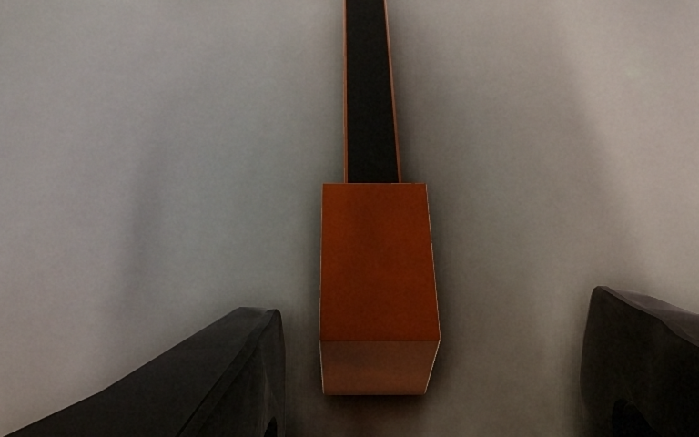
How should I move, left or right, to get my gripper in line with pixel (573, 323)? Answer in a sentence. Pixel (573, 323) is positioned to the gripper's right.
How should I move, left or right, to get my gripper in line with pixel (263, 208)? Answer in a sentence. Pixel (263, 208) is positioned to the gripper's left.
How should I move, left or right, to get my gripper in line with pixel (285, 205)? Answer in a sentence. Pixel (285, 205) is positioned to the gripper's left.
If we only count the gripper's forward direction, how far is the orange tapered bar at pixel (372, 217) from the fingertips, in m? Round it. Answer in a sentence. Counting only the direction the gripper points, the orange tapered bar at pixel (372, 217) is ahead of the jaw tips by 0.01 metres.
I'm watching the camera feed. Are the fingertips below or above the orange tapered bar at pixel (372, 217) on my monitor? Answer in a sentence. In the image, the fingertips are below the orange tapered bar at pixel (372, 217).
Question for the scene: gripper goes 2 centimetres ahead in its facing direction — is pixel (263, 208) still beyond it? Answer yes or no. yes
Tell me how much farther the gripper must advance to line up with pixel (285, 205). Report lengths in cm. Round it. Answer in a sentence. Counting only the direction the gripper points, pixel (285, 205) is ahead of the jaw tips by 3 centimetres.
